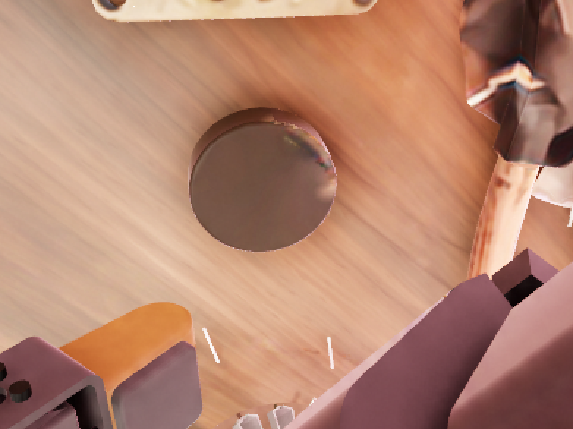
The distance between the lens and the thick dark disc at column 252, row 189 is 21.9 cm.
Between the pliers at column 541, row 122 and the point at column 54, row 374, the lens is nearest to the point at column 54, row 374.
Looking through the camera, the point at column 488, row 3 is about 21.3 cm away.
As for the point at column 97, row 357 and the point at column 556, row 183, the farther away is the point at column 556, row 183.
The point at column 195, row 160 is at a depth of 21.3 cm.
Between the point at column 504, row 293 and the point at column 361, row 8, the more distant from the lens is the point at column 361, row 8.
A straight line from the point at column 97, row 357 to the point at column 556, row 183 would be 17.8 cm long.
